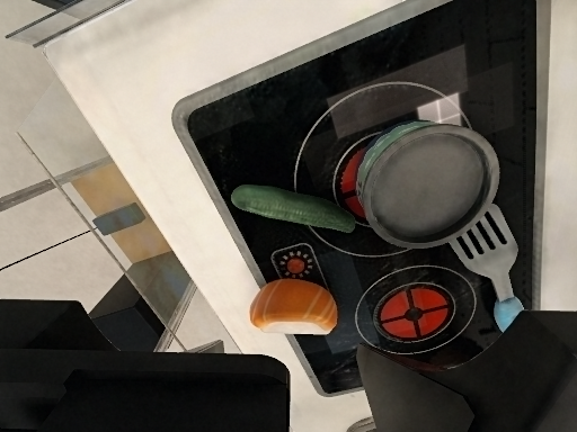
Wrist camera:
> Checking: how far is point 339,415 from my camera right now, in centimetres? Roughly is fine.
28 cm
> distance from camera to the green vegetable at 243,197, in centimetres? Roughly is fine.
15 cm
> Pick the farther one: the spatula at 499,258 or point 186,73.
the spatula at 499,258
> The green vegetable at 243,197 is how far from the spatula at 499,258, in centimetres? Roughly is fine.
16 cm
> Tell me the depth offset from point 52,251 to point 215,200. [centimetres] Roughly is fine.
-84 cm
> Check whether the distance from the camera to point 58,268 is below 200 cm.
yep
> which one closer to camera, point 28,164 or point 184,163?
point 184,163
